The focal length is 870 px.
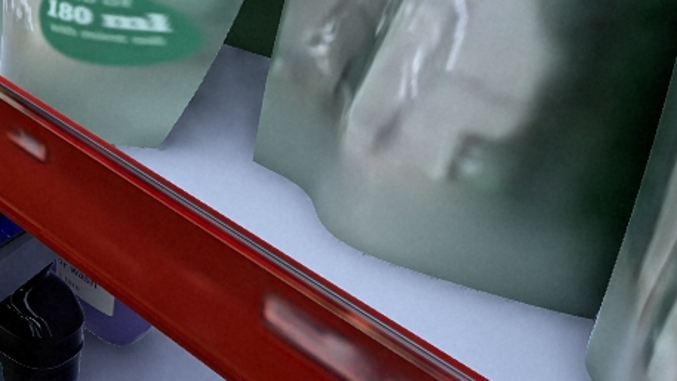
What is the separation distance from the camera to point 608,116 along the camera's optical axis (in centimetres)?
22.8

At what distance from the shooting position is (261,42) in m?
0.361

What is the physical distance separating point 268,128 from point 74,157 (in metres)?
0.067

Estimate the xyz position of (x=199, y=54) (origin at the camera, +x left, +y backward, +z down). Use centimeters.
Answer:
(4.4, -27.0, -4.2)

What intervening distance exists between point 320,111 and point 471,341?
8.3 cm

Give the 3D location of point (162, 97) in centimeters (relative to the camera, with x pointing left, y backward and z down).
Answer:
(5.7, -27.7, -3.0)

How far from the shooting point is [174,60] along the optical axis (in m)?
0.270

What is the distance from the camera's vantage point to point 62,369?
435 millimetres

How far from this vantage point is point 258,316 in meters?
0.225

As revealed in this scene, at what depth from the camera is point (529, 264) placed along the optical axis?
0.253m

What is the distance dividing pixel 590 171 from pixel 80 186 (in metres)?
0.139

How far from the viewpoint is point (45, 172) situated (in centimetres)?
25.7

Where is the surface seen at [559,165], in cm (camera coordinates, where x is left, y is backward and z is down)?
(-5.5, -23.6, -0.6)

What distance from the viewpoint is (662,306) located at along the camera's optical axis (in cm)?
19.8

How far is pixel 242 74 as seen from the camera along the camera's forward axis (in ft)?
1.139
